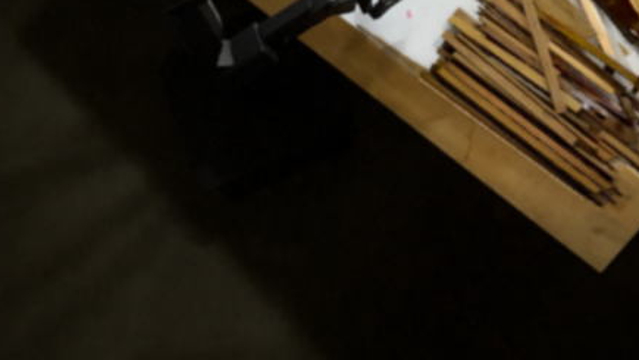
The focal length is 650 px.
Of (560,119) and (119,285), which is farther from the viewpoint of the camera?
(119,285)

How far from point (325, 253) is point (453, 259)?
1.497ft

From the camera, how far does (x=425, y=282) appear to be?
231.2 cm

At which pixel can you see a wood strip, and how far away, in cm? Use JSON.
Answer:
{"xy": [478, 58], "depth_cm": 162.5}

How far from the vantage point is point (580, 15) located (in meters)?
1.580

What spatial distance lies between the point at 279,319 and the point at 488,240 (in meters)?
0.797

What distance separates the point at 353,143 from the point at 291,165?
10.67 inches

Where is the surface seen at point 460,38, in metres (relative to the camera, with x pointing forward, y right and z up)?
(1.660, 0.348, 0.352)

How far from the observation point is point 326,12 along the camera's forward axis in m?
1.611

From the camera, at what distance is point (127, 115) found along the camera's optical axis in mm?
2771

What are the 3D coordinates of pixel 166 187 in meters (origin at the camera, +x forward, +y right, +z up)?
(2.641, -0.632, -0.030)

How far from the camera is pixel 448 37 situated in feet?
5.442

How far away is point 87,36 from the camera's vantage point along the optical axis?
115.20 inches

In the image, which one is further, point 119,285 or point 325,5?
point 119,285

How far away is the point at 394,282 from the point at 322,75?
0.779 meters

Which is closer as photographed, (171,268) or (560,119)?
(560,119)

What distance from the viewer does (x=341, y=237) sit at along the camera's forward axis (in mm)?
2420

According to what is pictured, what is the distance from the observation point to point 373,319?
2.321 metres
